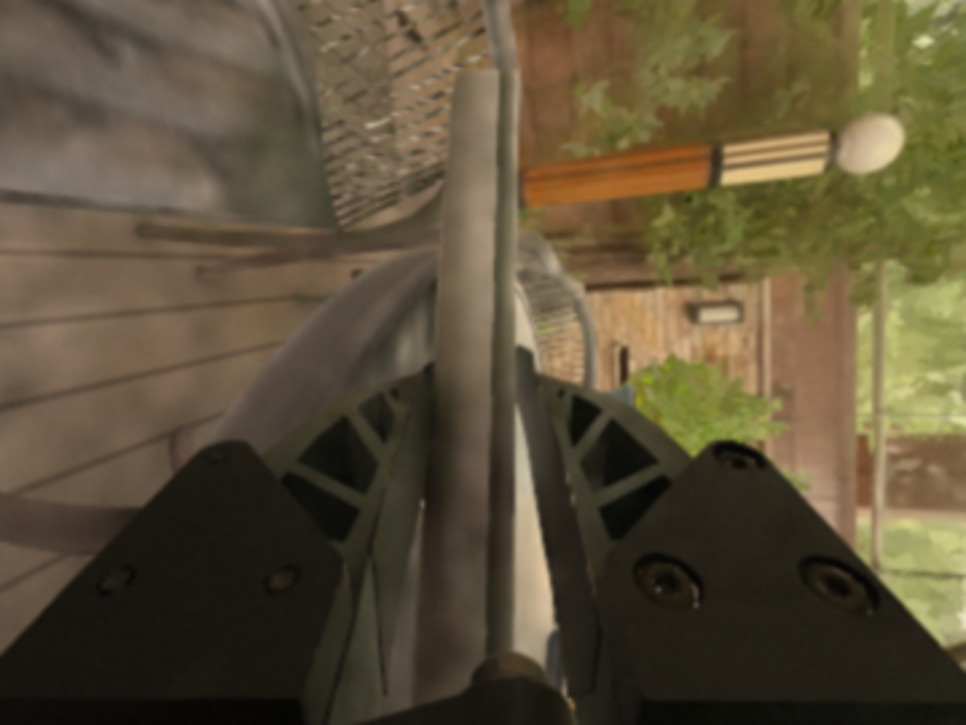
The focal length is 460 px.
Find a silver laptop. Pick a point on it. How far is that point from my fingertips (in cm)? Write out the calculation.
Where the fingertips would meet: at (473, 361), depth: about 12.7 cm
Silver laptop: at (468, 452), depth: about 9.4 cm
Ahead = object depth - fingertip depth = 9.4 - 12.7 = -3.3 cm
Right of the fingertips: about -0.1 cm
Down from the fingertips: about 1.8 cm
Straight-line distance = sqrt(ahead^2 + right^2 + down^2) = sqrt((-3.3)^2 + (-0.1)^2 + 1.8^2) = 3.8 cm
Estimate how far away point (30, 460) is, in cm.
66.0
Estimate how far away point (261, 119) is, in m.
0.551
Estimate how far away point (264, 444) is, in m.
0.126
